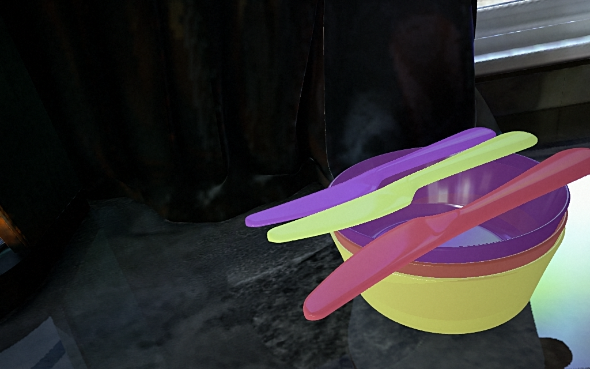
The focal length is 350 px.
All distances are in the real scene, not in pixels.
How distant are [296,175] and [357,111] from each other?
0.097 metres

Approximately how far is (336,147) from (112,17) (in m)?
0.315

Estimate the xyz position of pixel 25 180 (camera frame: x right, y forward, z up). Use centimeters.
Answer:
(-24.0, 31.1, 0.3)

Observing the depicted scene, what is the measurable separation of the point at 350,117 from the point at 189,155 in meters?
0.223

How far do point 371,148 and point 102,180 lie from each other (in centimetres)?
36.1

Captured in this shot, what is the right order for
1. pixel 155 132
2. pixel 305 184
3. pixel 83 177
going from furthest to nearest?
1. pixel 83 177
2. pixel 155 132
3. pixel 305 184

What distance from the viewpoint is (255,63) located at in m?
0.389

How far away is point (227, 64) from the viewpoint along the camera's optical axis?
1.389ft

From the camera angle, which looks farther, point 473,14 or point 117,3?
point 117,3

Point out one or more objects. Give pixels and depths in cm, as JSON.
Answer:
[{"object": "yellow-green knife", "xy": [392, 199], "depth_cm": 17.7}, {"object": "orange bowl", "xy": [481, 266], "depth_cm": 14.1}, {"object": "purple knife", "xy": [477, 134], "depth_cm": 22.6}, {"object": "red knife", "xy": [476, 213], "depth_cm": 14.8}, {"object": "yellow bowl", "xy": [405, 307], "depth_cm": 16.9}]

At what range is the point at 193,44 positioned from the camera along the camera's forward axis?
367 mm

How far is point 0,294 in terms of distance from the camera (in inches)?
10.32

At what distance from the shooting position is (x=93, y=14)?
41.9 centimetres

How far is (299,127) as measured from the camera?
0.414 m

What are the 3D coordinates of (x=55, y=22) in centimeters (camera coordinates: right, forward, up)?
(-27.3, 39.8, 18.5)

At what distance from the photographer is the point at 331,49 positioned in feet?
1.037

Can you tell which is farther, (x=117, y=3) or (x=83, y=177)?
(x=83, y=177)

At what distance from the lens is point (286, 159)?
37.8 centimetres
